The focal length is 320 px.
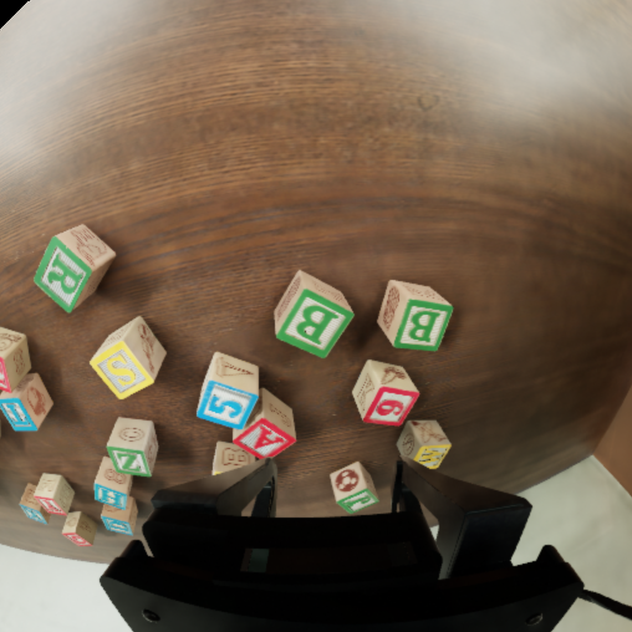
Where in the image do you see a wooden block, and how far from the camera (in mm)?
(128, 360), 152 mm

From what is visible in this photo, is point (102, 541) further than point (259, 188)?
Yes

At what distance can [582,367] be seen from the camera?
0.26 meters

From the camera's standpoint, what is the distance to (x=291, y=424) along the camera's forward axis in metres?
0.20

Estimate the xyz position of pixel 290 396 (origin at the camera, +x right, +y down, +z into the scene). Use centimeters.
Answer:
(-1.8, 5.4, 21.4)

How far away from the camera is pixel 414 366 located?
21.9cm

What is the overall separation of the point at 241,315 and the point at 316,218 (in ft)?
0.23

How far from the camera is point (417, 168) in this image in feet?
0.53

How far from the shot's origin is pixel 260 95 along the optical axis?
0.13 meters

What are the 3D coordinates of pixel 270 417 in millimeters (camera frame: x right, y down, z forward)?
(-28, 61, 186)

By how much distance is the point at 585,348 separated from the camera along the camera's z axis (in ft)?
0.81

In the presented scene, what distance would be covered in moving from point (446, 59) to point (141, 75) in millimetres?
163

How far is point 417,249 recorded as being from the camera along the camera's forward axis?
0.594 ft

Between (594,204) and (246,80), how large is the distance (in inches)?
10.32

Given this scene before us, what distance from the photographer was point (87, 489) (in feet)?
0.76

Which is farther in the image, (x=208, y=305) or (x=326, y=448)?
(x=326, y=448)

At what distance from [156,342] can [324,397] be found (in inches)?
4.64

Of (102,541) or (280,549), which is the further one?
(102,541)
